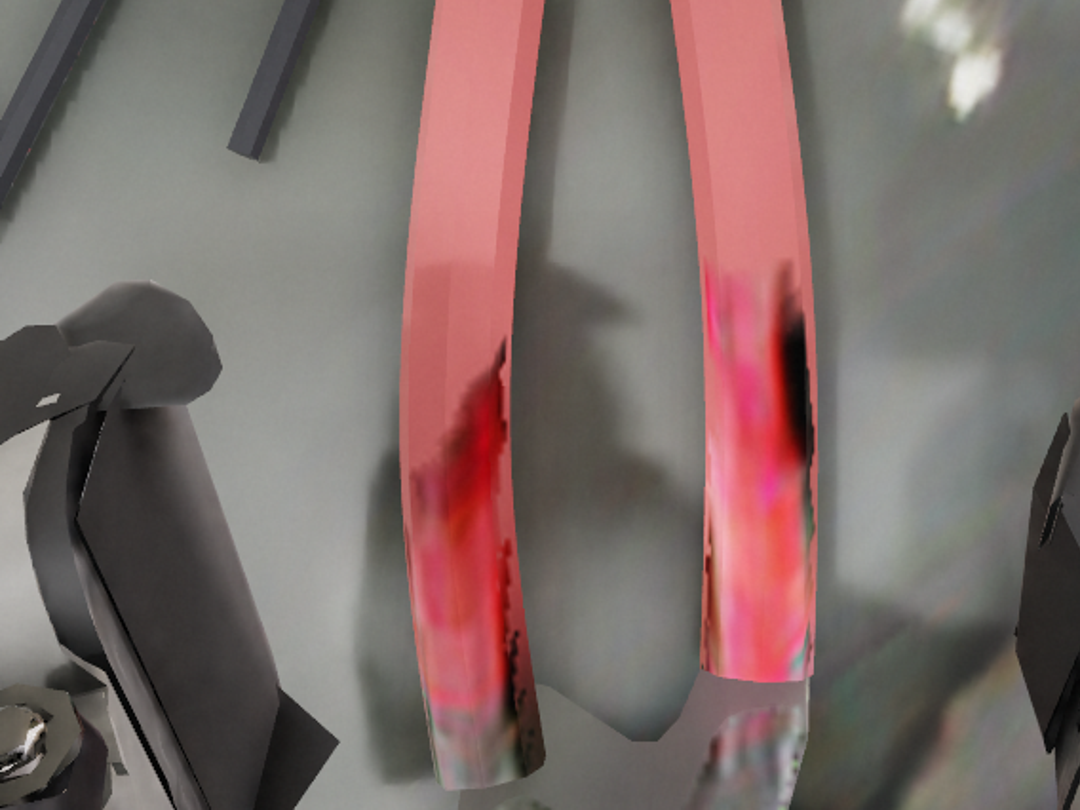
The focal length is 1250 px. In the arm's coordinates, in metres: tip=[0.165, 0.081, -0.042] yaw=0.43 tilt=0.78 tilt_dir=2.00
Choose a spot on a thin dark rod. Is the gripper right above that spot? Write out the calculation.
Thin dark rod: at (31, 94)
Where the gripper would land: (641, 417)
Error right in the image ≈ -0.080 m
Error up in the image ≈ 0.044 m
Image right, in the arm's axes = (cos(yaw), sin(yaw)) = (cos(0.43), sin(0.43)) = (0.909, 0.417)
Image up, in the arm's axes = (-sin(yaw), cos(yaw)) = (-0.417, 0.909)
Move = error right × image right + error up × image up = -0.080 × (0.909, 0.417) + 0.044 × (-0.417, 0.909) = (-0.091, 0.007) m
Target = tip + move = (0.165, 0.081) + (-0.091, 0.007) = (0.074, 0.088) m
Length of the move = √((-0.091)² + 0.007²) = 0.091 m
Lined up (within 0.02 m)? 0.091 ≥ 0.02, so no
